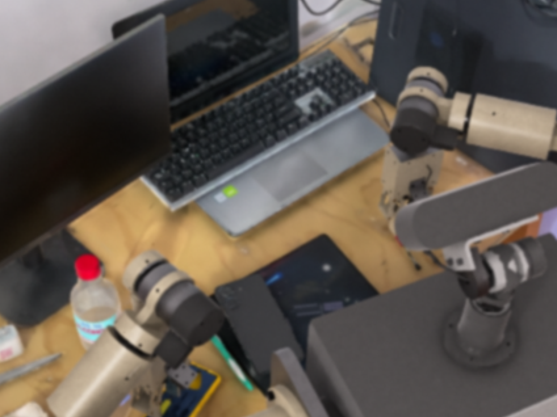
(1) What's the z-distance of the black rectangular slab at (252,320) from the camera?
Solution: ~1.68m
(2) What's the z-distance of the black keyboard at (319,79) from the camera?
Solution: ~1.97m
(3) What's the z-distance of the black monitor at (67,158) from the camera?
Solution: ~1.58m
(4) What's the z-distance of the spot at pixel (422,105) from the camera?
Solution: ~1.47m
